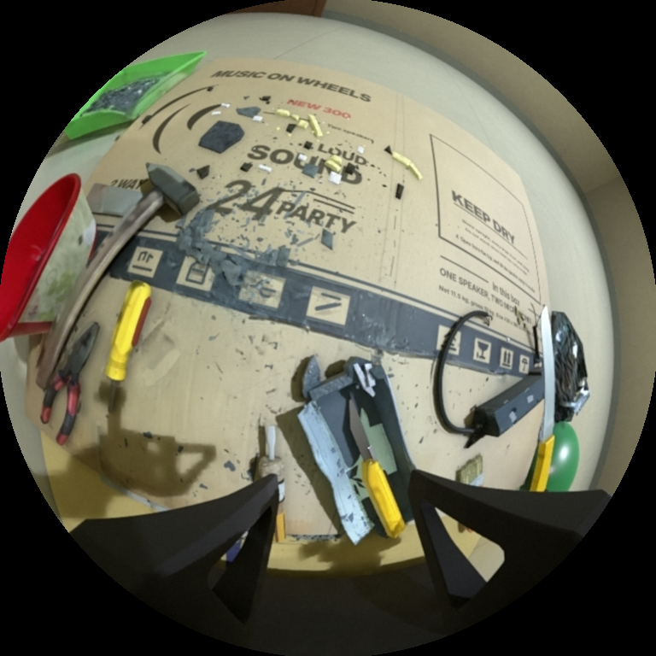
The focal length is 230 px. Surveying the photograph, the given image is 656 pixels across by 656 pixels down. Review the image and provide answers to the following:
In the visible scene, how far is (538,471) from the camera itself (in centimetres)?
12.6

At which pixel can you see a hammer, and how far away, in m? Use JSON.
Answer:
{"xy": [183, 194], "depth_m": 0.195}

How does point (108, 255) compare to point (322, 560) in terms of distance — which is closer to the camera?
point (108, 255)

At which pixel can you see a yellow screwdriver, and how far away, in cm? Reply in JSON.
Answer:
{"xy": [129, 321], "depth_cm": 17.7}

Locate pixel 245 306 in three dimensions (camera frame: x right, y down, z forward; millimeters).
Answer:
(-89, -23, 234)

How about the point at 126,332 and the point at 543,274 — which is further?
the point at 543,274

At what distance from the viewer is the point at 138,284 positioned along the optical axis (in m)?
0.182

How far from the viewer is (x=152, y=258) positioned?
8.28 inches

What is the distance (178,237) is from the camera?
22.1cm

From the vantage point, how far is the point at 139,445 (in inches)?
7.13

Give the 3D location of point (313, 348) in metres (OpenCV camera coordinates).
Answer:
(-0.015, 0.023, 0.246)

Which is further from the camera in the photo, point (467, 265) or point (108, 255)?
point (467, 265)

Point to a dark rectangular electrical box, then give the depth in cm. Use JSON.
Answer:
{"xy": [522, 395], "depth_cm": 27.5}

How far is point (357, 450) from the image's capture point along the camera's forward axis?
24.1cm

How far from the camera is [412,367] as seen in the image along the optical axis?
273 mm

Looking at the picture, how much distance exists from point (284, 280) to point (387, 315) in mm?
129

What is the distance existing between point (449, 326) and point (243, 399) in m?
0.285

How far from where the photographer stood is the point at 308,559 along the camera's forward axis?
216mm

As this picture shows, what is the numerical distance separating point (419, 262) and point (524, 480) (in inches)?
23.81

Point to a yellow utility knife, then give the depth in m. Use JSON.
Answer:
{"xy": [376, 484], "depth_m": 0.218}

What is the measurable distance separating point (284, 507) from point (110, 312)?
32.3 centimetres
